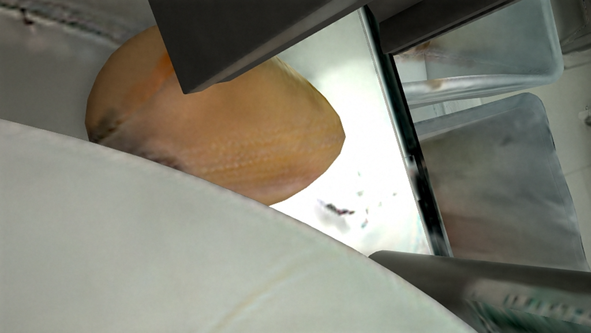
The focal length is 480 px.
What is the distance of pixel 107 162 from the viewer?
64 millimetres

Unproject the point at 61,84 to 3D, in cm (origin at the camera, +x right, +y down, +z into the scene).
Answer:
(-7.9, -2.8, 16.2)

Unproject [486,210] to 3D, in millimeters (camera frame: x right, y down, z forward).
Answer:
(261, 60, 653)

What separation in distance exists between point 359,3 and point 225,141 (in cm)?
7.2

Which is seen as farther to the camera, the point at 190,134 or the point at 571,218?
the point at 571,218

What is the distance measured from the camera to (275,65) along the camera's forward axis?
0.154m

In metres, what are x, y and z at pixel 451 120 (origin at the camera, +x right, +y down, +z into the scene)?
(0.163, -0.048, 0.497)

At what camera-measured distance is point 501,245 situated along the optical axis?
2.137ft

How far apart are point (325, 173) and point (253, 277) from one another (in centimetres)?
12.6

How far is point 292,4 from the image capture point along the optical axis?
69 millimetres

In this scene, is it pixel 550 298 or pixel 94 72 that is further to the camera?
pixel 94 72

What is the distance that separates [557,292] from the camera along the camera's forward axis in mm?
112

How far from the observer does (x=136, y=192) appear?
0.065 meters

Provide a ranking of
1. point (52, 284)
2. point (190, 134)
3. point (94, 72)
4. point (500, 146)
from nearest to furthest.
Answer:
point (52, 284), point (190, 134), point (94, 72), point (500, 146)

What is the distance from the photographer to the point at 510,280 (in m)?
0.126

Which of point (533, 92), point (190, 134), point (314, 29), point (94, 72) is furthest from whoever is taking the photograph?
point (533, 92)

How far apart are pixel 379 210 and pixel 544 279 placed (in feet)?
0.288

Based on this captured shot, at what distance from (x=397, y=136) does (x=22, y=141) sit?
0.573ft

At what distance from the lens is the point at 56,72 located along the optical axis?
16.2 cm

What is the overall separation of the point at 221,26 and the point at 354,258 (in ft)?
0.144

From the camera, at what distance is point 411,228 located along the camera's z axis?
0.206 m

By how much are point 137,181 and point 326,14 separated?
36mm

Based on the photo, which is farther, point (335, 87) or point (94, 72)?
point (335, 87)
